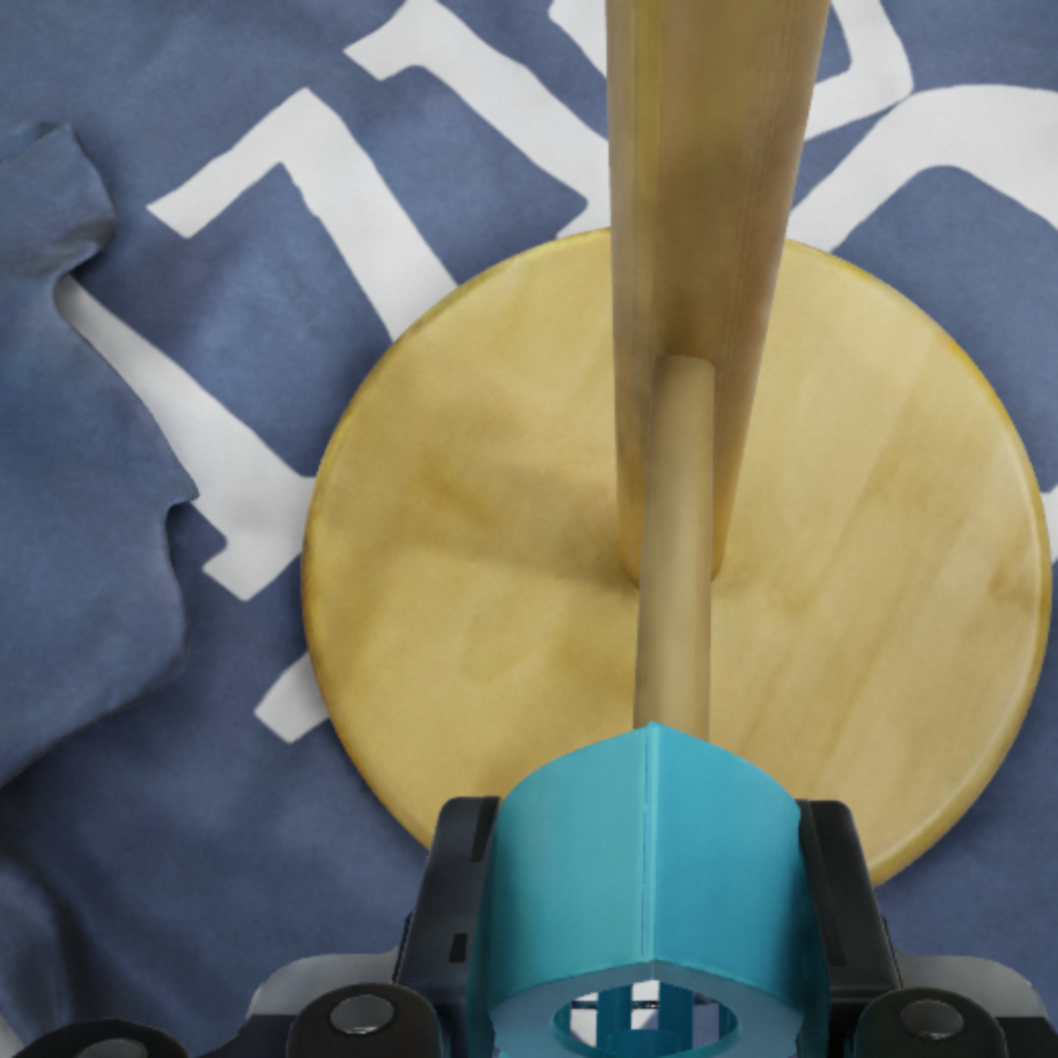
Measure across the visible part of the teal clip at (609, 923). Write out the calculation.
Real size ~ 3.0 cm
Edge pixels: (492, 919), (802, 931)
Size in the image = sqrt((802 - 492)**2 + (931 - 919)**2) = 310 px
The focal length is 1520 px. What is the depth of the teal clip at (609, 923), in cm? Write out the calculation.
Distance from the camera = focal length * real size / size in the image = 1520 * 3.0 / 310 = 14.7 cm
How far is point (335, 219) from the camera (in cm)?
36.8
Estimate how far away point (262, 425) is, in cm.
35.2
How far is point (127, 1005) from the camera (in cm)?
30.8
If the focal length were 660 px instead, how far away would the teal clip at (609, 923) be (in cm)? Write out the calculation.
Distance from the camera = focal length * real size / size in the image = 660 * 3.0 / 310 = 6.4 cm
